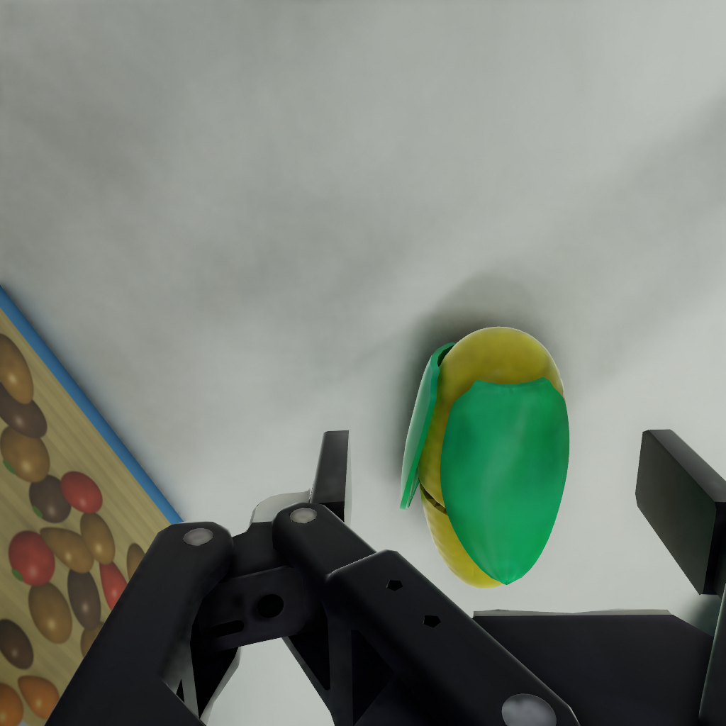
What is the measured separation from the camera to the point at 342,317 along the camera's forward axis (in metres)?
0.186

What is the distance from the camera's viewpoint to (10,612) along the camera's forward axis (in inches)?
5.76

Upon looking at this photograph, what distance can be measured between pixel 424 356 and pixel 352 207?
48mm

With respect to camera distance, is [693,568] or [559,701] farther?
[693,568]

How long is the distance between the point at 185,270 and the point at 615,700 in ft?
0.467

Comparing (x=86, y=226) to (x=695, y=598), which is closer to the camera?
(x=86, y=226)

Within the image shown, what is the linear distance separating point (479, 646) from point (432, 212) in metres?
0.115

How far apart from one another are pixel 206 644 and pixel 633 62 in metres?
0.153

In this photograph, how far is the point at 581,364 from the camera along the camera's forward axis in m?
0.192

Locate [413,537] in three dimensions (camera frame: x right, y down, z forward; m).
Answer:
(0.017, 0.060, 0.226)

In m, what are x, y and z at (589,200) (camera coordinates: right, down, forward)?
(0.058, -0.041, 0.169)

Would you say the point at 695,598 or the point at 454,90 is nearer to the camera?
the point at 454,90

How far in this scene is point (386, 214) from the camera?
0.171 m

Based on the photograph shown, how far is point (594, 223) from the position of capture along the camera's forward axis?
17.1cm

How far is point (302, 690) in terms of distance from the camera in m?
0.269

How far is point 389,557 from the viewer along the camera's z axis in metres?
0.101

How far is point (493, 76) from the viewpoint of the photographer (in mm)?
155

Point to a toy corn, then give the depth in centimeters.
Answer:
(504,400), 15.6 centimeters
